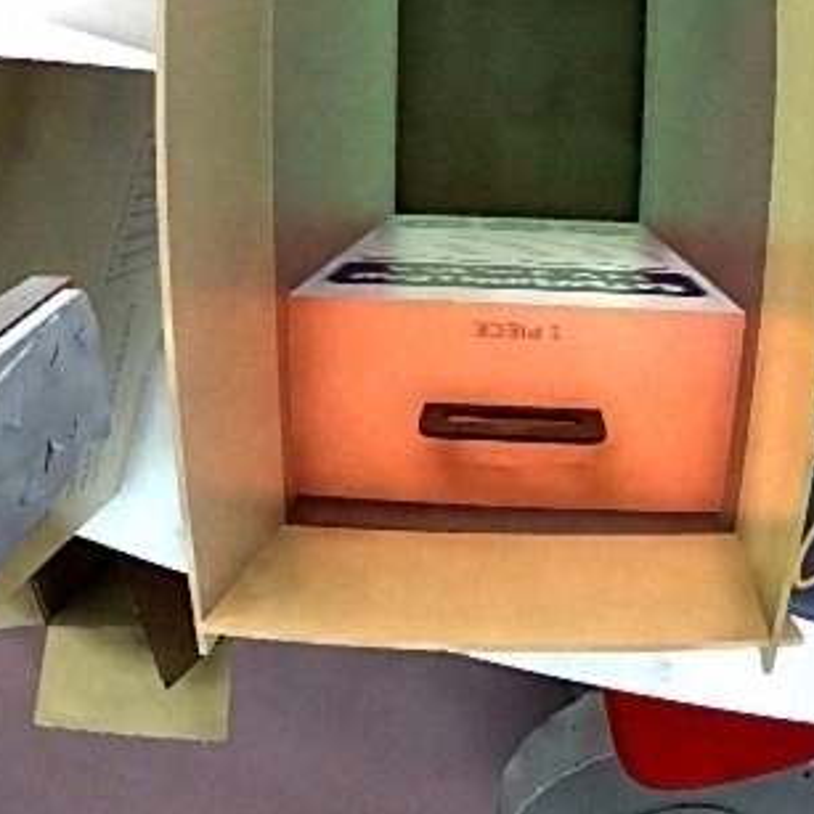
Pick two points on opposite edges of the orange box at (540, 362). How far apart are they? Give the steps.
Actual span ≈ 10.9 cm
Opposite edges: (289, 352), (739, 371)
Span in pixels = √((739 - 289)² + (371 - 352)²) = 450 px
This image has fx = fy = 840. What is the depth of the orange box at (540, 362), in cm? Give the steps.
Depth = focal length · actual span / span in pixels = 840 · 10.9 / 450 = 20.3 cm
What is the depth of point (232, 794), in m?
1.517
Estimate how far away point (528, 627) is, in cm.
14.8
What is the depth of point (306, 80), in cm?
20.4
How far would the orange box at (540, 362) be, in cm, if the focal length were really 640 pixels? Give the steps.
Depth = focal length · actual span / span in pixels = 640 · 10.9 / 450 = 15.5 cm
